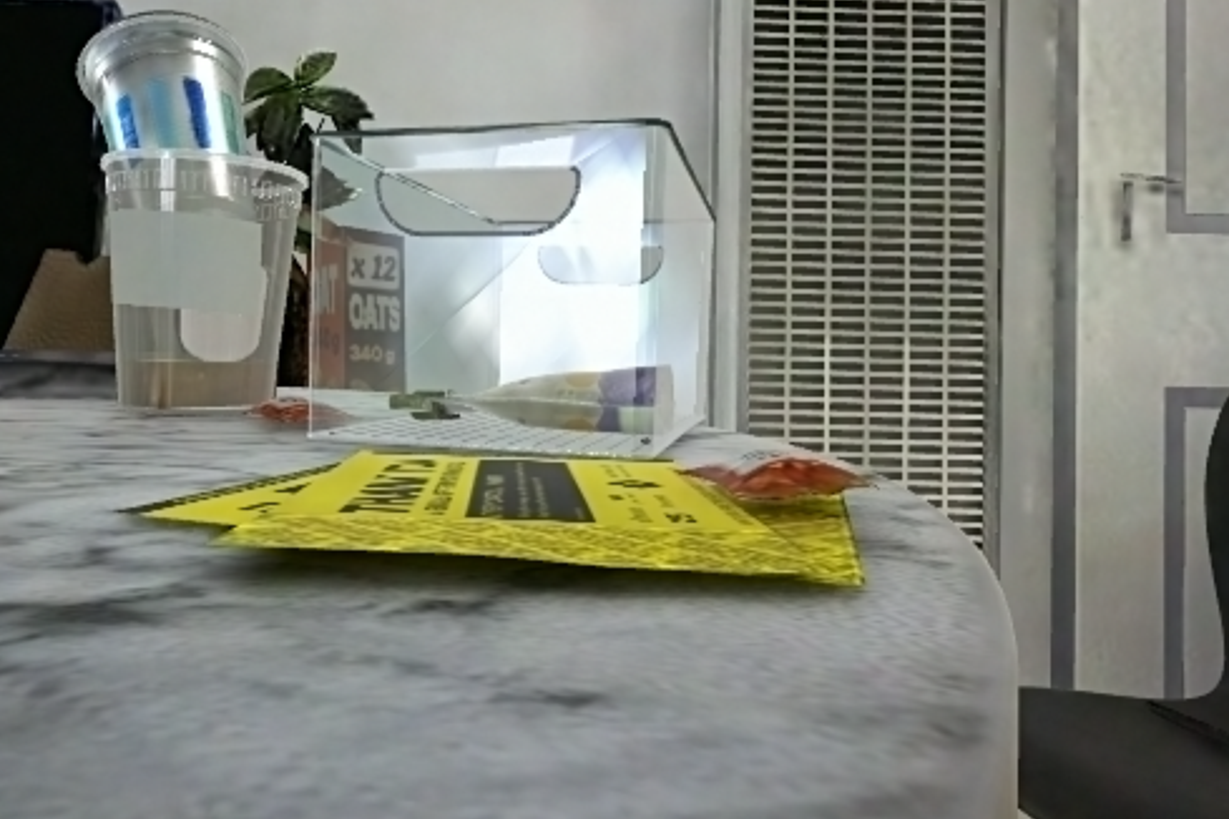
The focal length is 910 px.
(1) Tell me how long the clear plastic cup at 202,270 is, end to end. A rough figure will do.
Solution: Around 14 centimeters
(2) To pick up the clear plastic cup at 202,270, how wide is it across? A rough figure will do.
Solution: Around 9 centimeters
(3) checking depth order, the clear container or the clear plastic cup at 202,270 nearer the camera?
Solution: The clear container
